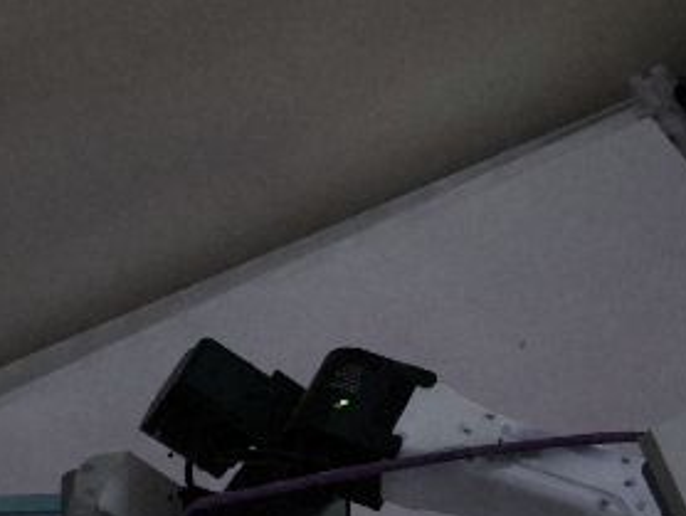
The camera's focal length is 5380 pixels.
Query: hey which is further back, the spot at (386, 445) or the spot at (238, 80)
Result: The spot at (238, 80).
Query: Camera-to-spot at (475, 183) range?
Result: 3.80 m.
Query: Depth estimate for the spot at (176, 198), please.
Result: 3.70 m.
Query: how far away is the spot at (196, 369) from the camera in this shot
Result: 3.15 m.
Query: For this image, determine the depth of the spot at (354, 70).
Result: 3.70 m.
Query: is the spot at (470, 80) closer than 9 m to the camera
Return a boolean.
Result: True
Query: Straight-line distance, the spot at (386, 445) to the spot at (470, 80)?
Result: 0.74 m.
